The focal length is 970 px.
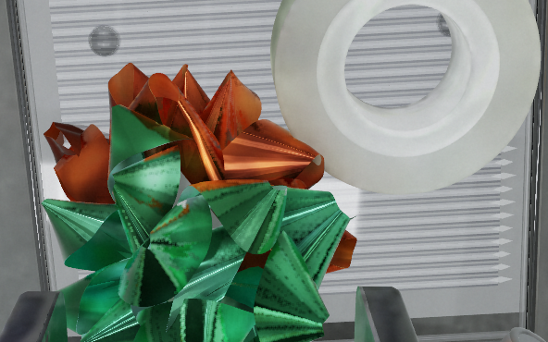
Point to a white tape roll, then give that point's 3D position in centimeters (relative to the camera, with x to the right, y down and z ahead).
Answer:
(369, 146), at (2.0, -0.5, 20.0)

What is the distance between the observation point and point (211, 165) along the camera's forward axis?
193 millimetres

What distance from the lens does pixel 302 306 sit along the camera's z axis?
6.70 inches

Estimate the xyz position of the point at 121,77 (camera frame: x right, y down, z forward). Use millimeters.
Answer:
(-32, -20, 206)

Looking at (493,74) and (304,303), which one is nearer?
(304,303)

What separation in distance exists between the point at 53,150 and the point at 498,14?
9.9 centimetres

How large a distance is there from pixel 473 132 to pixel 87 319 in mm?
87

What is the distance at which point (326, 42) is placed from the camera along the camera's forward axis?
19.3cm

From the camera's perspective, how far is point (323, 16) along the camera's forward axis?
19.1cm

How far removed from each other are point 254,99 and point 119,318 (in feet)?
0.18

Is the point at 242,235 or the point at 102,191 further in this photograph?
the point at 102,191

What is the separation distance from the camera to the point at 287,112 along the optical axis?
7.75 inches

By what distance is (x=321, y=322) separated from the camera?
0.550ft

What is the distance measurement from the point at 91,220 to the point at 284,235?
37 millimetres

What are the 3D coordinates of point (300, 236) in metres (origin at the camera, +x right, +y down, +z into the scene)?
(0.005, 0.012, 0.181)

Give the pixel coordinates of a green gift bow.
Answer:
[235,323]

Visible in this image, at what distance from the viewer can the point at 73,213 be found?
0.18 m

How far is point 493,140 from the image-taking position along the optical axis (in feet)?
0.66
